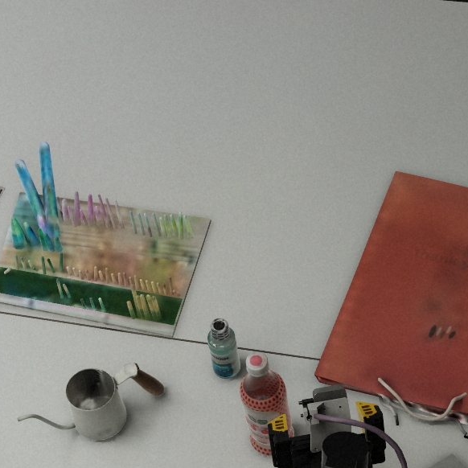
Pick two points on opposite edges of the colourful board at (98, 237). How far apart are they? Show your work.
Actual size ≈ 29.7 cm
Edges: (11, 220), (199, 258)
Apparent size = √((199 - 11)² + (258 - 220)²) = 192 px
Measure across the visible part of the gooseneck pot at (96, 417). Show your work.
Actual size ≈ 10.7 cm
Edges: (70, 377), (114, 434)
Apparent size = √((114 - 70)² + (434 - 377)²) = 72 px
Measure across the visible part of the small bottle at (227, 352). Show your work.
Actual size ≈ 4.0 cm
Edges: (210, 356), (238, 351)
Apparent size = √((238 - 210)² + (356 - 351)²) = 28 px
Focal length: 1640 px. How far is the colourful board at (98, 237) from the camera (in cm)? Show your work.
Depth = focal length × actual size / apparent size = 1640 × 29.7 / 192 = 253.7 cm
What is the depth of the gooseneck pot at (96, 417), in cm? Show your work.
Depth = focal length × actual size / apparent size = 1640 × 10.7 / 72 = 243.7 cm
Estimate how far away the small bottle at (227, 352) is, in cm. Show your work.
Depth = focal length × actual size / apparent size = 1640 × 4.0 / 28 = 234.3 cm
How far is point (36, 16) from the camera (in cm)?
284.8
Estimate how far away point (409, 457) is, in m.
2.304
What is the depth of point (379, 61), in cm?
270.9
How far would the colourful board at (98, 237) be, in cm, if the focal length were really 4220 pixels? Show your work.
Depth = focal length × actual size / apparent size = 4220 × 29.7 / 192 = 652.8 cm
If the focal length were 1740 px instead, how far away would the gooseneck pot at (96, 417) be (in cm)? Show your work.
Depth = focal length × actual size / apparent size = 1740 × 10.7 / 72 = 258.6 cm
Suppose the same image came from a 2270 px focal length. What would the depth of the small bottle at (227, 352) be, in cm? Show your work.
Depth = focal length × actual size / apparent size = 2270 × 4.0 / 28 = 324.3 cm
